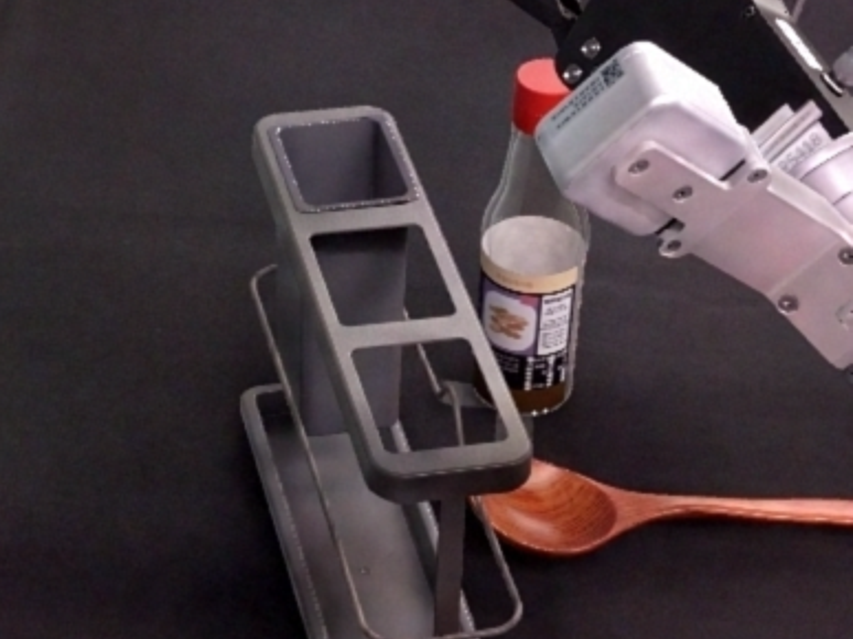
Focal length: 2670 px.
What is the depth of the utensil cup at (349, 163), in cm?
109.8
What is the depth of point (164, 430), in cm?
119.9
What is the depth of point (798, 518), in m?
1.14
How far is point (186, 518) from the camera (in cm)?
115.3
